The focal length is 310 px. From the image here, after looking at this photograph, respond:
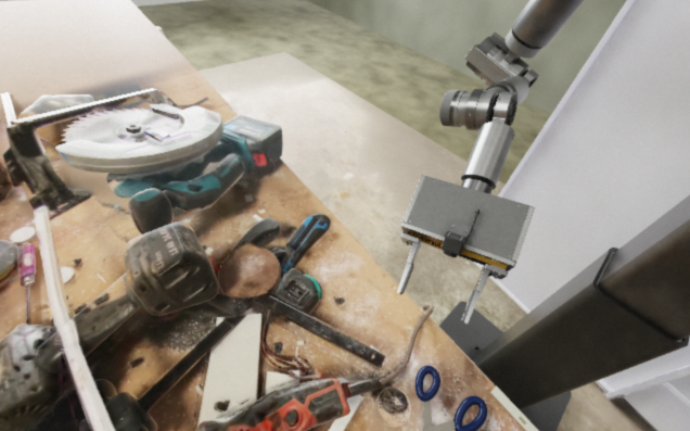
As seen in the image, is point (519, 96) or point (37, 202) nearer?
point (37, 202)

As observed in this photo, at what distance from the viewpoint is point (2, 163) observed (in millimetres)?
525

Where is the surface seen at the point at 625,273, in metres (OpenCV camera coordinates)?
(0.499, 0.102, 0.554)

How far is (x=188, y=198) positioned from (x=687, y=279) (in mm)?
782

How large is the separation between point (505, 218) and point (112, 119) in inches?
23.67

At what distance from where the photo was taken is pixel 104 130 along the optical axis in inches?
18.23

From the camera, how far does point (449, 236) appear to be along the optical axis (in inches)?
15.23

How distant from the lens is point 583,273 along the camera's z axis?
0.719 m

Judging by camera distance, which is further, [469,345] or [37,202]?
[469,345]

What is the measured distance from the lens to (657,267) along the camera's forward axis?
512mm

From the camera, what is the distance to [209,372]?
0.372 meters

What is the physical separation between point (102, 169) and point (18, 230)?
23.7cm

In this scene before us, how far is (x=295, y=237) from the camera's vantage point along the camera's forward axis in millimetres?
525

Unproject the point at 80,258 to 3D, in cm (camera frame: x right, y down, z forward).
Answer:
(-39.8, 6.5, 46.7)

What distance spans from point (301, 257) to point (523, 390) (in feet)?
2.610

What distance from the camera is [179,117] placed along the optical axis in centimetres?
51.8

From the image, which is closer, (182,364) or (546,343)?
(182,364)

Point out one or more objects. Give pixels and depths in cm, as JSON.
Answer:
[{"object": "off-white trim strip", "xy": [509, 408], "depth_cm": 39.4}, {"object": "teal circular saw", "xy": [168, 152], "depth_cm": 41.4}, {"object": "blue handled scissors", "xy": [427, 394], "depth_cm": 39.1}, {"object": "long white trim strip", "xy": [75, 356], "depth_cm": 31.3}, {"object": "black bar clamp", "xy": [128, 407], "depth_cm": 31.2}, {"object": "white board strip", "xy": [230, 358], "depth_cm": 38.6}]
